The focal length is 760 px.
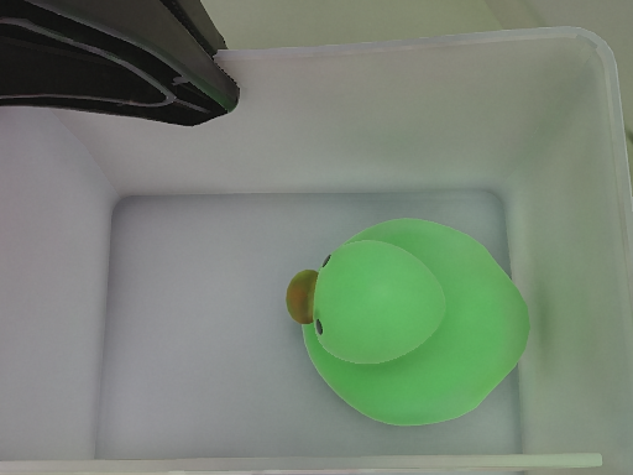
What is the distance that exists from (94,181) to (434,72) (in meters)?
0.094

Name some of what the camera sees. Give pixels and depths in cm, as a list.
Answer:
- green rubber duck (397, 287): 14.7 cm

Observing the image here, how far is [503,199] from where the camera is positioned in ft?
0.664

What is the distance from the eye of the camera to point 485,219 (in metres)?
0.203

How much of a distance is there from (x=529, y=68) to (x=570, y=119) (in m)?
0.015

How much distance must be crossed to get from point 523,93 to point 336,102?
0.123 feet

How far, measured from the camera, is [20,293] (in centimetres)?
14.9

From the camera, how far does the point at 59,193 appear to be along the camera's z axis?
168 millimetres

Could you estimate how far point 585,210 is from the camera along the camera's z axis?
0.141 meters

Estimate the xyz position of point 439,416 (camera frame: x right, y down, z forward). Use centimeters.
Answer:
(2.8, 4.1, 17.3)

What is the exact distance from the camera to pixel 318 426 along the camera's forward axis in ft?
0.623

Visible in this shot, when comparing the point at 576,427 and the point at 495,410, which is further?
the point at 495,410

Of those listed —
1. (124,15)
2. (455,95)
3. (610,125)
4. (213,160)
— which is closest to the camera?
(124,15)

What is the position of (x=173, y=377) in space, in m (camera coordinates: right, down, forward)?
(-0.037, 0.036, 0.196)

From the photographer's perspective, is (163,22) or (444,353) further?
(444,353)

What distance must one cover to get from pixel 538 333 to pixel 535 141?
44 millimetres

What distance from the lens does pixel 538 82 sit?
0.484 ft

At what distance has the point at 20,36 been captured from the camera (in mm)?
133
